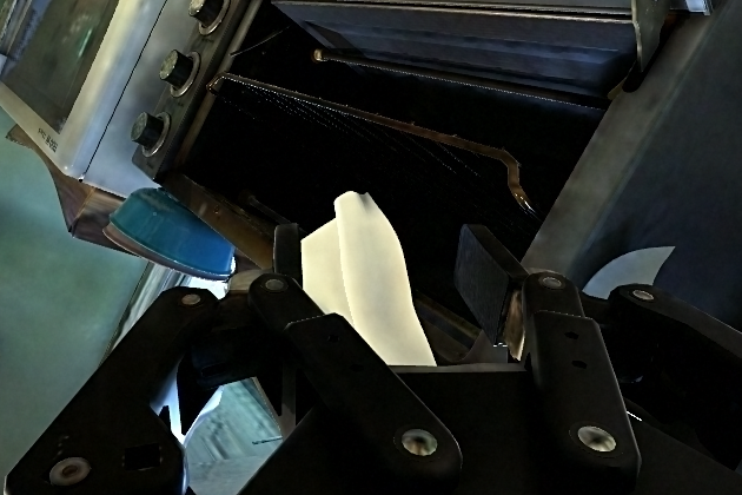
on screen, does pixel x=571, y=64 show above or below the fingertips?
Above.

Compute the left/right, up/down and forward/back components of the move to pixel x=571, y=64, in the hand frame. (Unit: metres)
right 0.133, up 0.038, forward 0.145

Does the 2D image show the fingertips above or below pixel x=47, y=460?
Above.

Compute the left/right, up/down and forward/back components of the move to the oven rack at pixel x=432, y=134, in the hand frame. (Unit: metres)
right 0.043, up 0.013, forward 0.093

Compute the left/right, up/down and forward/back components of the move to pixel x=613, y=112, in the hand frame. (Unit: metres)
right 0.102, up 0.031, forward 0.050

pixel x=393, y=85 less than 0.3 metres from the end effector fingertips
No.

